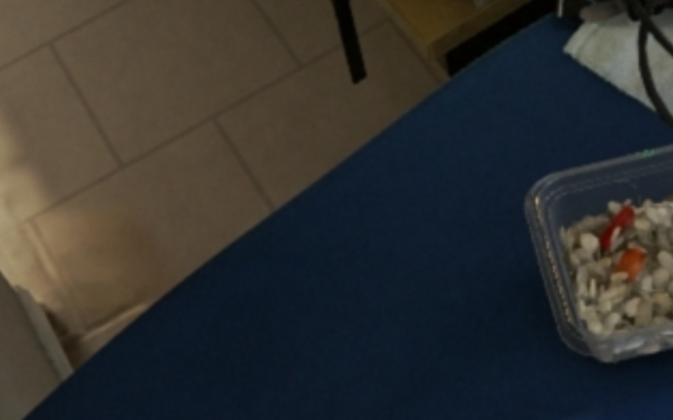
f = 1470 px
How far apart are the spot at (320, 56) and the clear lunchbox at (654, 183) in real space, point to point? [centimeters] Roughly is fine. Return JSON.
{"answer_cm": 136}
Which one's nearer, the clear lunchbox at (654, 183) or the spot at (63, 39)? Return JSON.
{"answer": "clear lunchbox at (654, 183)"}
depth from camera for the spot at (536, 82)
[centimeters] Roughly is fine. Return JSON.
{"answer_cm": 110}
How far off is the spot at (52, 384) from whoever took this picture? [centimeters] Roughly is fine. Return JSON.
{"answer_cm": 185}
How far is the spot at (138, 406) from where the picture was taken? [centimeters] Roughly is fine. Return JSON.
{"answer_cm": 101}
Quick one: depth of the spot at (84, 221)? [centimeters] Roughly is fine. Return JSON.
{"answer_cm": 221}
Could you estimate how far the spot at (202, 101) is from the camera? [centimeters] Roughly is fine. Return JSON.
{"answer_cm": 229}
